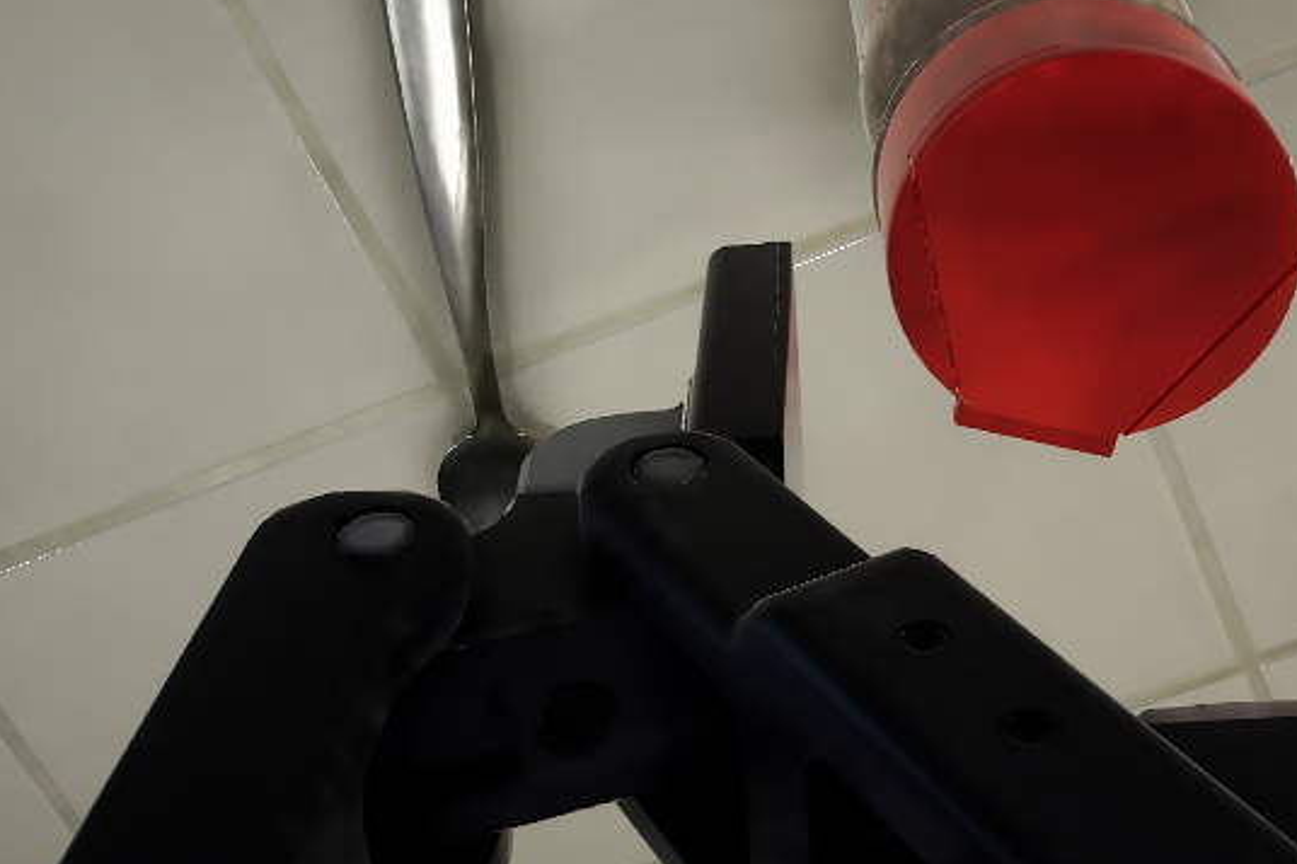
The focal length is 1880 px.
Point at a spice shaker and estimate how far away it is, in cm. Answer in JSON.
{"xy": [1041, 85], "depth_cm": 18.7}
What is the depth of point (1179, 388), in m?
0.200
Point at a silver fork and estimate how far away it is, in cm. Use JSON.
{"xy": [436, 76], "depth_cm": 29.7}
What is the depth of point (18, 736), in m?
0.359
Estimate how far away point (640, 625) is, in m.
0.120
